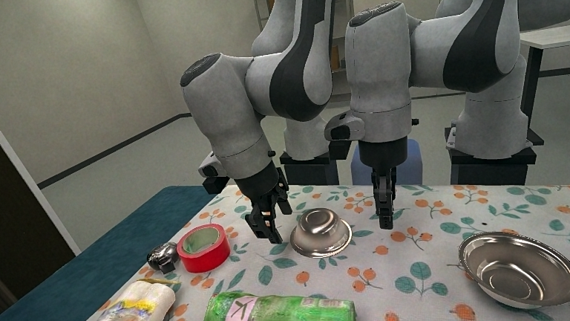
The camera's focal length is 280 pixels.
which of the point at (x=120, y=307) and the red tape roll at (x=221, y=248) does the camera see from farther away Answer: the red tape roll at (x=221, y=248)
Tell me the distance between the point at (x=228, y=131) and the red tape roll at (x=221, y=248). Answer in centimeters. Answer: 27.6cm
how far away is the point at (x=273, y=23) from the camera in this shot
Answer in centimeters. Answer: 71.1cm
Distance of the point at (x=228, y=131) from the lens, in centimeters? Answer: 39.6cm
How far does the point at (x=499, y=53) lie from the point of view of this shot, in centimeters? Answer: 32.2cm
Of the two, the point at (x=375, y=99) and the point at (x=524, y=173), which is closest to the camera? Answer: the point at (x=375, y=99)
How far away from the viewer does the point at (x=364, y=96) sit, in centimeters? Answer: 39.1cm
